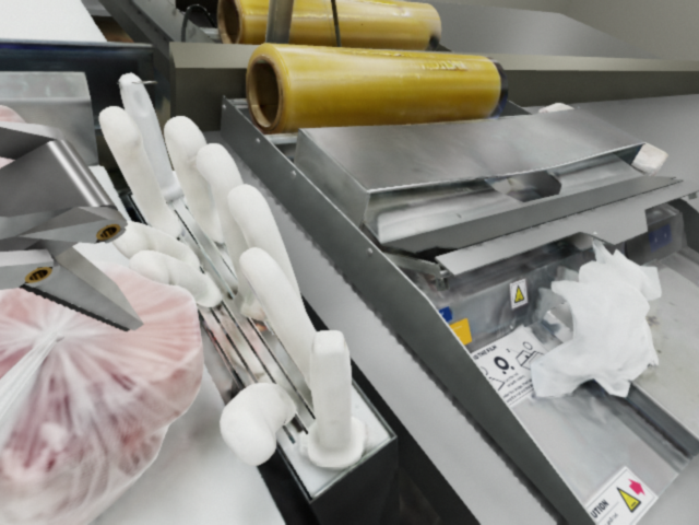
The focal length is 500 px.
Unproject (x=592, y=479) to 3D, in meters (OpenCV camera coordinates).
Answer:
(0.171, 0.153, 0.345)

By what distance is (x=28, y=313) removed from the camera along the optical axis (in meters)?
0.27

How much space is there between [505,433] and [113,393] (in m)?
0.25

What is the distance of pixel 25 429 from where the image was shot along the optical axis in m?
0.24

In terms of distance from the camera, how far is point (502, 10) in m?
1.78

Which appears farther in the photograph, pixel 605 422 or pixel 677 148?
pixel 677 148

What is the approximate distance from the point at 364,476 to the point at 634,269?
0.29 meters

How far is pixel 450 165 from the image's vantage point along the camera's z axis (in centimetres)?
49.5

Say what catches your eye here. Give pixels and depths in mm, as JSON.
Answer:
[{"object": "crumpled white paper", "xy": [613, 361], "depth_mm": 390}, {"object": "white handled sharpening steel", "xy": [328, 371], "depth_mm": 259}, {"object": "knife", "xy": [253, 418], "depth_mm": 250}]

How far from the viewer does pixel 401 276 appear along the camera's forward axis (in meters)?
0.40

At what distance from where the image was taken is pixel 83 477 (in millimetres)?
251

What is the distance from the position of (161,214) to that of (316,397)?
0.27m

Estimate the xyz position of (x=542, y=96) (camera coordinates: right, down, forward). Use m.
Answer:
(0.389, -0.334, 0.992)

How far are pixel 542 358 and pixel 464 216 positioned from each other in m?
0.15

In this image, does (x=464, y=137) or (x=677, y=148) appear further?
(x=677, y=148)

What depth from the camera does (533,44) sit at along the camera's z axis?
1.46 meters

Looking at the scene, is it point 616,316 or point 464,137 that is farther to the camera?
point 464,137

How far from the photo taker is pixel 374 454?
0.34 meters
